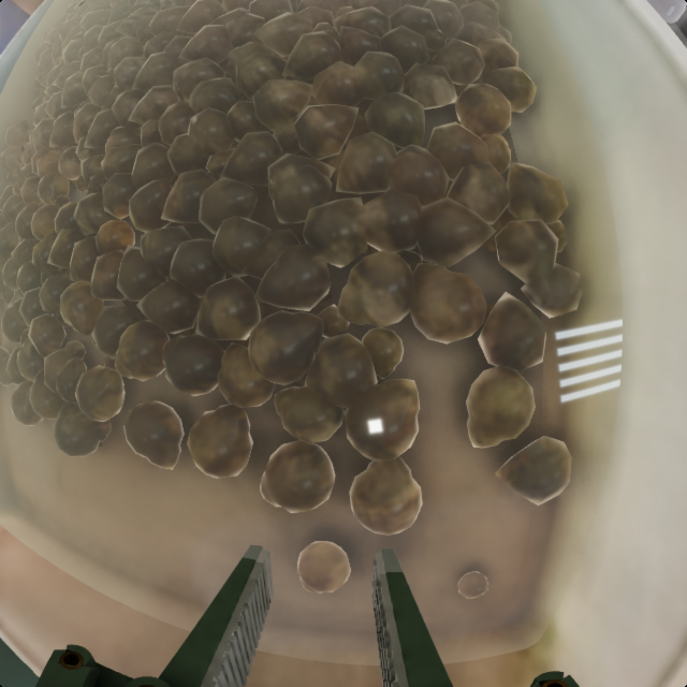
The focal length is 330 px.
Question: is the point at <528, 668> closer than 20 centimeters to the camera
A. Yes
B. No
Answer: A

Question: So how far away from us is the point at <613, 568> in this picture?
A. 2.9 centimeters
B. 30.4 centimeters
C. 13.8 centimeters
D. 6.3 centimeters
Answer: D

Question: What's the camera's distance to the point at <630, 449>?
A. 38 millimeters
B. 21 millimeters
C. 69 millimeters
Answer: C

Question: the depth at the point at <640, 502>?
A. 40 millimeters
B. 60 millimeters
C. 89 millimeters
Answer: B

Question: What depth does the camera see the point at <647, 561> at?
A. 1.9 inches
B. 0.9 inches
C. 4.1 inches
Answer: A

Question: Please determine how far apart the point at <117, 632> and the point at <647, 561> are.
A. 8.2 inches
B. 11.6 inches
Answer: A

